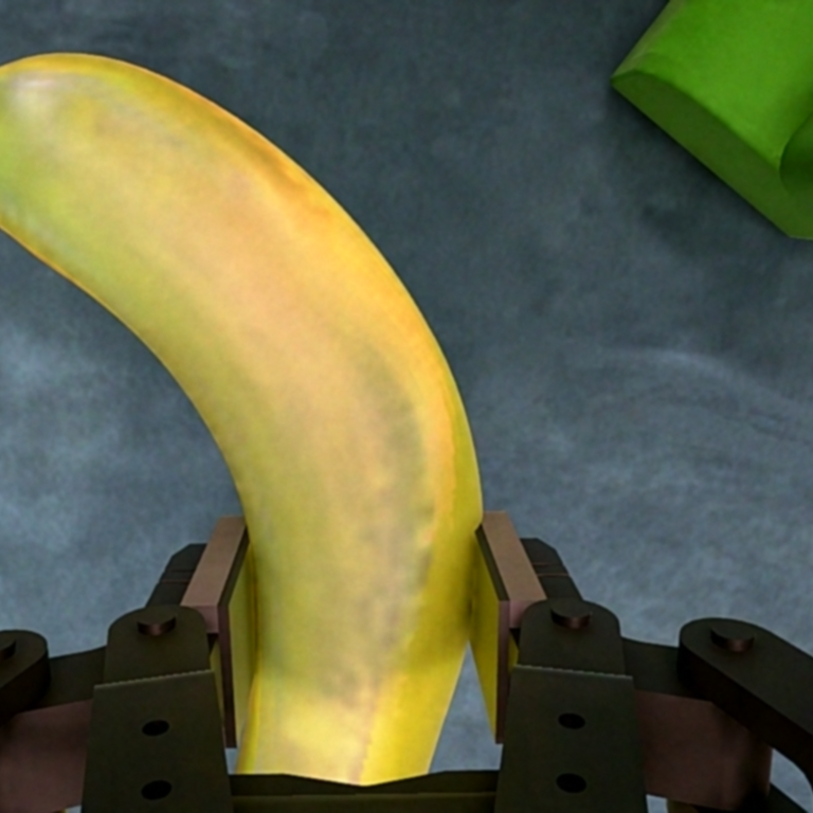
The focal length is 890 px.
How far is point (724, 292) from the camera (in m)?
0.23
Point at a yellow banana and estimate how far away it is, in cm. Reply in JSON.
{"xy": [216, 265], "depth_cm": 12.3}
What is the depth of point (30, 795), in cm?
10.6
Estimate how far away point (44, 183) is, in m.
0.12
